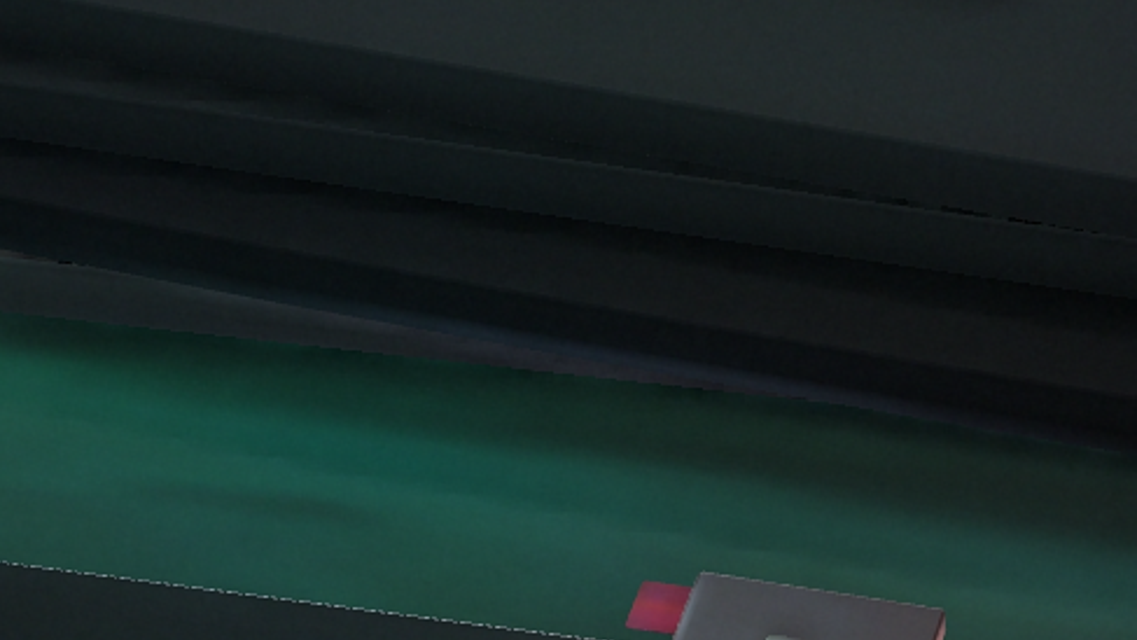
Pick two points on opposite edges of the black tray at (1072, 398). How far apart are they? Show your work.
Physical size ≈ 2.0 cm
Opposite edges: (503, 343), (527, 212)
Size in the image = sqrt((527 - 503)^2 + (343 - 212)^2) = 133 px
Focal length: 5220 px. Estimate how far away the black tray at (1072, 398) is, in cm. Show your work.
Distance = focal length * physical size / size in the image = 5220 * 2.0 / 133 = 78.5 cm
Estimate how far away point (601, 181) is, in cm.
77.0
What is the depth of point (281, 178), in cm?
79.1
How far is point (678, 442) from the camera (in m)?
0.791
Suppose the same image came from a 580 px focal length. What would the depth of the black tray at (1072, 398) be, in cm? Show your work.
Distance = focal length * physical size / size in the image = 580 * 2.0 / 133 = 8.7 cm
